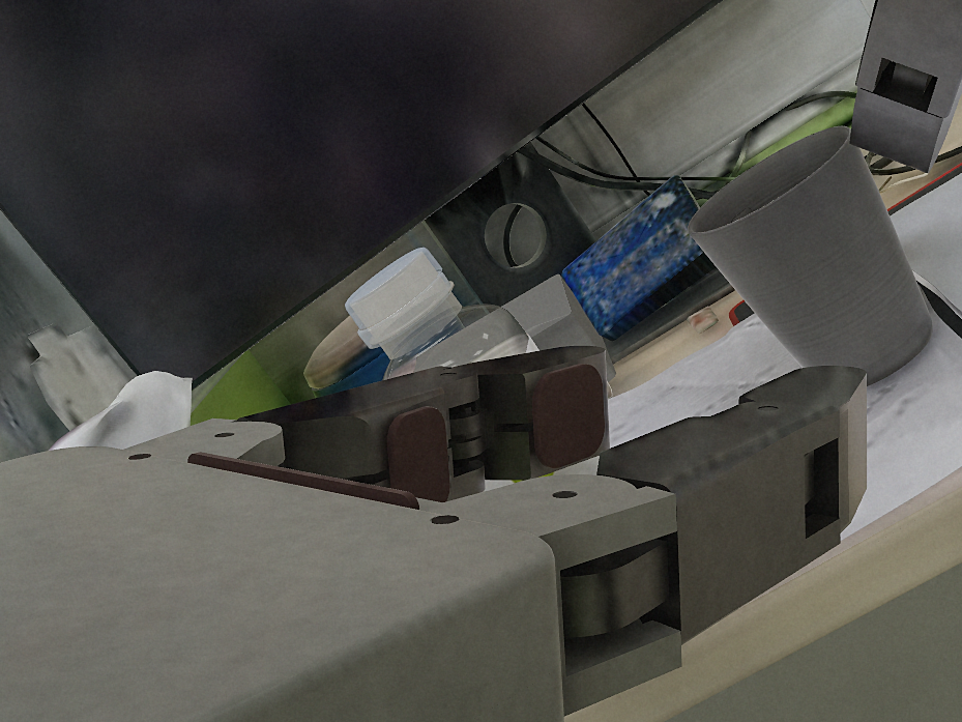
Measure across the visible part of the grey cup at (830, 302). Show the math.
Real span ≈ 12.3 cm
Opposite edges: (760, 161), (871, 384)
Span in pixels = √((871 - 760)² + (384 - 161)²) = 249 px
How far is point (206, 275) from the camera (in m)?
0.834
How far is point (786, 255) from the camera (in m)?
0.546
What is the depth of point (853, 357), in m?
0.568
